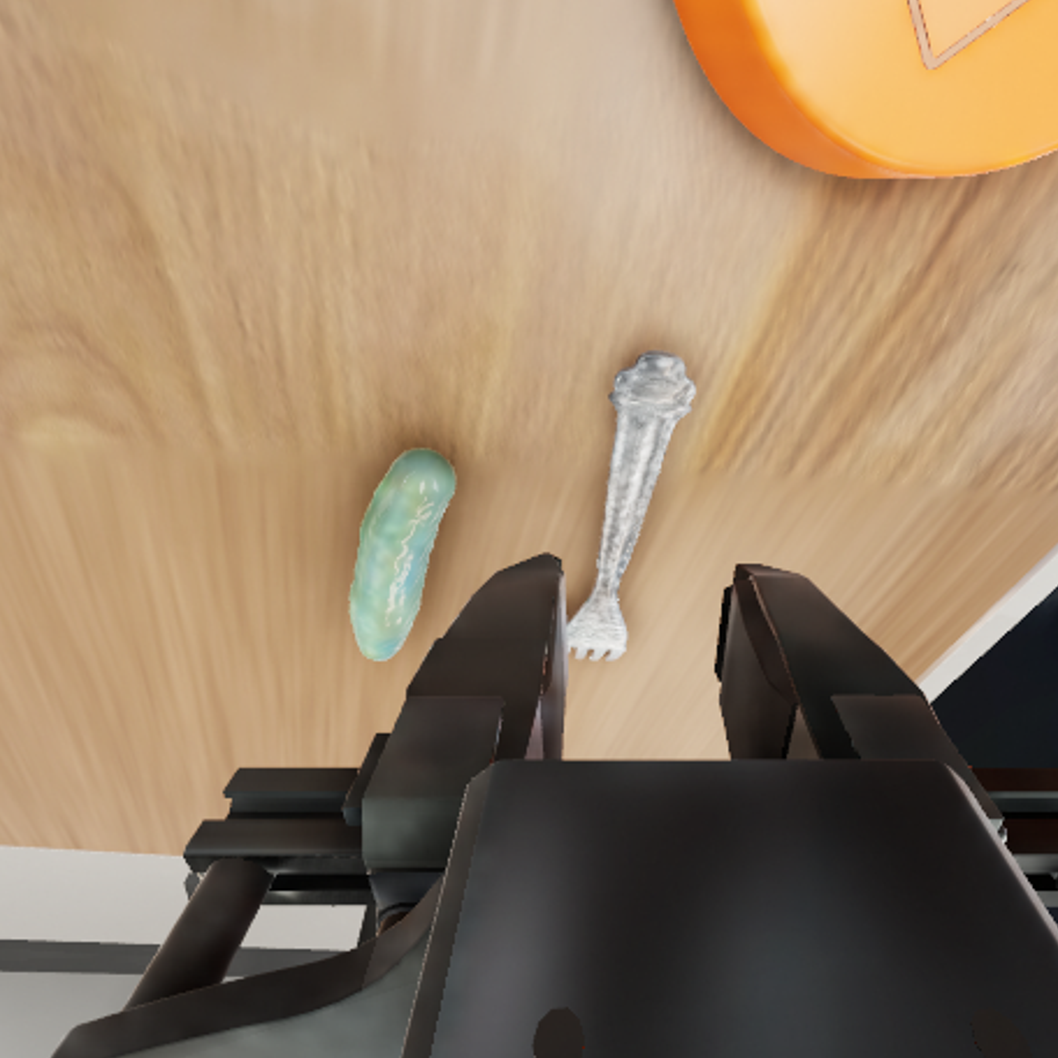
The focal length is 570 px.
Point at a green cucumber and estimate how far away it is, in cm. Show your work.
Location: (381, 562)
Edges: (360, 542), (429, 562)
Apparent span = sqrt((429 - 360)^2 + (562 - 542)^2) = 72 px
Actual span ≈ 1.8 cm
Depth = focal length * actual span / apparent span = 570 * 1.8 / 72 = 14.2 cm
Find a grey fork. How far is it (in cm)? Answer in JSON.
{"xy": [641, 411], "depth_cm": 13.8}
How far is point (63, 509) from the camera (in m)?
0.151
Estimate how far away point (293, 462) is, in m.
0.146
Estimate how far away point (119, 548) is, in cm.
16.0
